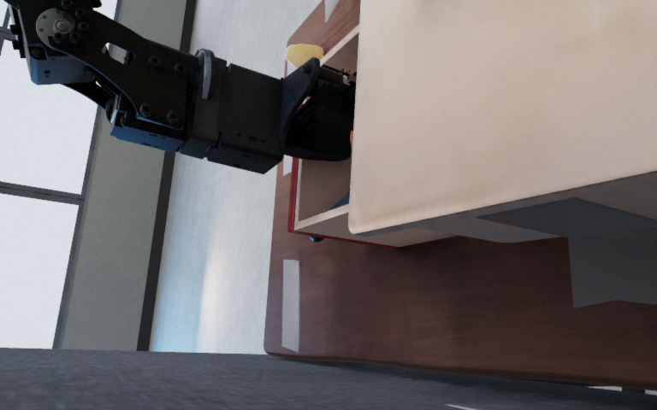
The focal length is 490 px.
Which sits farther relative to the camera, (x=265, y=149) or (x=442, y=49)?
(x=265, y=149)

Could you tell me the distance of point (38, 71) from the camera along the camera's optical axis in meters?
0.218

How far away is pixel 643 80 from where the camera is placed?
117mm

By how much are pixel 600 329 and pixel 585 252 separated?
35mm

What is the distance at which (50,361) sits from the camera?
12.94 inches

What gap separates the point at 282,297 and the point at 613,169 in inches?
16.38

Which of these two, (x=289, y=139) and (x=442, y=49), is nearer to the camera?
(x=442, y=49)

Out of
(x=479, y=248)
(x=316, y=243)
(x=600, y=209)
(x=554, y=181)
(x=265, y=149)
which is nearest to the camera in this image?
(x=554, y=181)

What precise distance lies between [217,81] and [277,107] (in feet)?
0.111

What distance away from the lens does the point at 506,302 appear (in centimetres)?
25.9

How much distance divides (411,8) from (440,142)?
0.069 meters

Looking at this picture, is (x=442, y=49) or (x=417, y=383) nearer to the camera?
(x=442, y=49)

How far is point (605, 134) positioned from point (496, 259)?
156mm

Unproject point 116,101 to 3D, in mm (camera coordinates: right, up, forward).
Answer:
(-98, 48, 224)

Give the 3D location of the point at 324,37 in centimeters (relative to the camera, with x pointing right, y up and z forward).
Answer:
(-0.4, 18.2, 52.4)

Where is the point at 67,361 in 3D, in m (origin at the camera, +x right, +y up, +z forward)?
(-0.181, -0.109, 0.336)

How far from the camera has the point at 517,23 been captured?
0.154 metres

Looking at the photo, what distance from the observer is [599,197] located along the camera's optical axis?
0.165m

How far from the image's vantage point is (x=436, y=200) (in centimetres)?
17.4

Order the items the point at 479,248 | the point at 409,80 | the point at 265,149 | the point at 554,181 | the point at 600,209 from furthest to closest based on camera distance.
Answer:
the point at 479,248 > the point at 265,149 > the point at 409,80 > the point at 600,209 > the point at 554,181

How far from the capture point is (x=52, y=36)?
20.7 cm

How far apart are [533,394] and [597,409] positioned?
0.056m

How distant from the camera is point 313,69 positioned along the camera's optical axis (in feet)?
0.765
